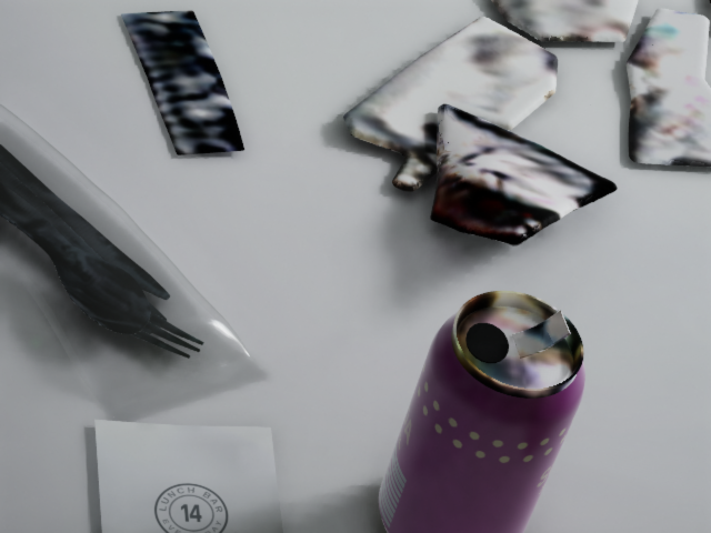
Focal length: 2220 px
- For this image, is the surface at (354,215) less than 70 cm away from the camera? (Y/N)
- N.
- What's the straight distance from the black-and-white rectangle at pixel (189,108) over to the surface at (109,169)?
- About 6.3 cm.
- Calculate the distance from the purple soda can at pixel (472,416) to the flat white scrap at pixel (486,49).
- About 36.9 cm.
- The purple soda can at pixel (472,416) — depth?
- About 88.4 cm.
- Distance of the black-and-white rectangle at pixel (189,108) from the lens?
- About 113.1 cm.
- Let me know whether the flat white scrap at pixel (486,49) is farther from the camera than 300 cm. (Y/N)
- N.
